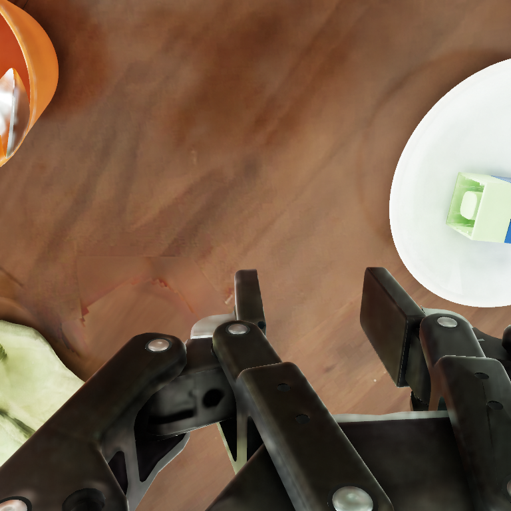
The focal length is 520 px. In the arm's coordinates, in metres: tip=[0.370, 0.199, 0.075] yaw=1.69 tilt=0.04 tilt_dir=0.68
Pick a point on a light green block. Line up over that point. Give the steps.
Light green block: pixel (490, 221)
Going straight down, the gripper lands at: (262, 182)
Offset right in the picture ≈ 0.118 m
Offset up in the picture ≈ -0.013 m
Picture right, in the arm's axes = (cos(yaw), sin(yaw)) = (cos(1.69), sin(1.69)) = (-0.119, 0.993)
Picture up, in the arm's axes = (-sin(yaw), cos(yaw)) = (-0.993, -0.119)
Move = offset right * picture right + offset up * picture up = 0.118 * (-0.119, 0.993) + (-0.013) * (-0.993, -0.119) = (-0.001, 0.119) m
Target = tip + move = (0.370, 0.199) + (-0.001, 0.119) = (0.369, 0.318) m
Length of the move = sqrt((-0.001)^2 + 0.119^2) = 0.119 m
Lined up before the move (within 0.02 m)? 0.119 >= 0.02, so no
